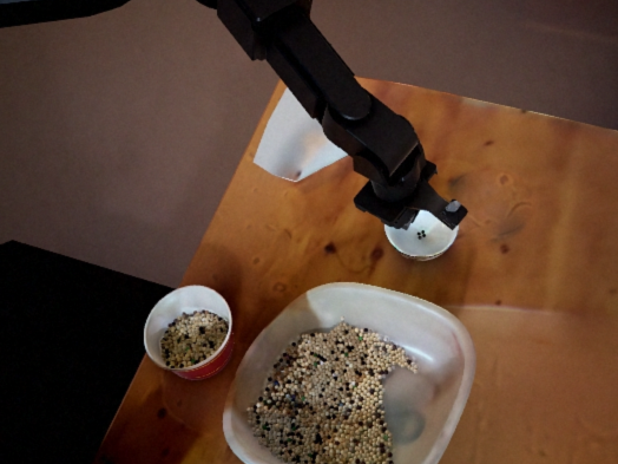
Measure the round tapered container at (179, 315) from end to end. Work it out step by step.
True size ≈ 12.4 cm
Edge pixels: (189, 285), (189, 378)
Apparent size = 378 - 285 = 93 px
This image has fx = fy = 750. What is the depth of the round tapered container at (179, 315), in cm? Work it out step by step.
Distance = focal length · true size / apparent size = 750 · 12.4 / 93 = 100.0 cm
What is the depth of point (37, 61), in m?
2.369
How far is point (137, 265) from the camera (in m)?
1.955
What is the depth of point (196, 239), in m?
1.996
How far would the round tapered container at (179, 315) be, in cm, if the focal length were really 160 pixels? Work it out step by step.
Distance = focal length · true size / apparent size = 160 · 12.4 / 93 = 21.3 cm
